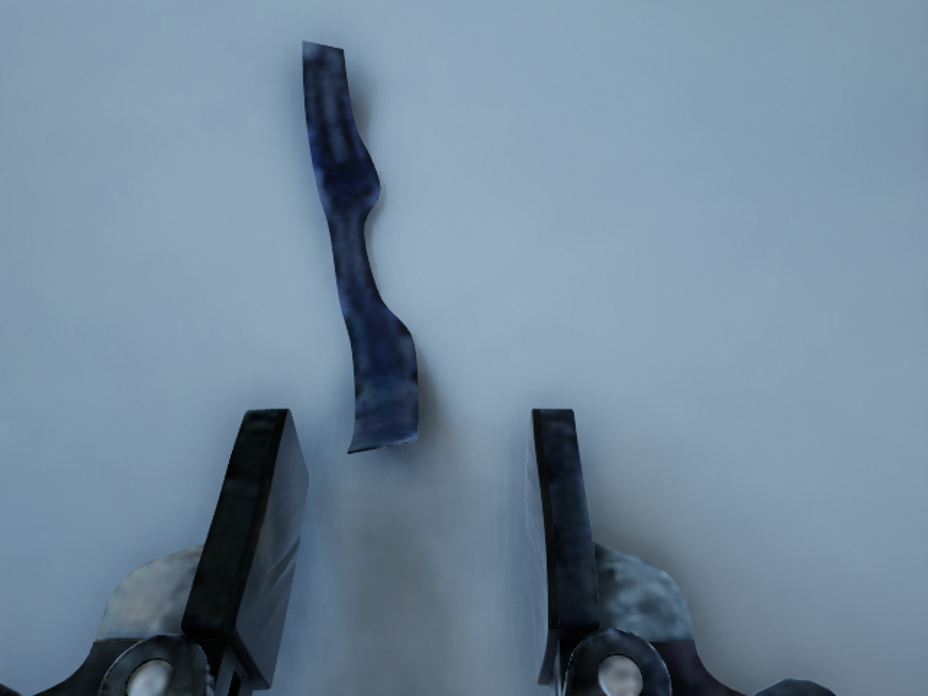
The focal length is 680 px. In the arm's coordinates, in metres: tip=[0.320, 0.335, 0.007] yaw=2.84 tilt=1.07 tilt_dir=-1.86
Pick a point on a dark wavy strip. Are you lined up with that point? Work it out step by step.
Dark wavy strip: at (382, 408)
Spot straight below the gripper: (420, 446)
Error right in the picture ≈ -0.007 m
Error up in the picture ≈ 0.005 m
Picture right, in the arm's axes = (cos(yaw), sin(yaw)) = (cos(2.84), sin(2.84)) = (-0.955, 0.297)
Picture up, in the arm's axes = (-sin(yaw), cos(yaw)) = (-0.297, -0.955)
Move = error right × picture right + error up × picture up = -0.007 × (-0.955, 0.297) + 0.005 × (-0.297, -0.955) = (0.005, -0.007) m
Goal = tip + move = (0.320, 0.335) + (0.005, -0.007) = (0.325, 0.328) m
Length of the move = √(0.005² + (-0.007)²) = 0.009 m
Lined up (within 0.02 m)? 0.009 < 0.02, so yes
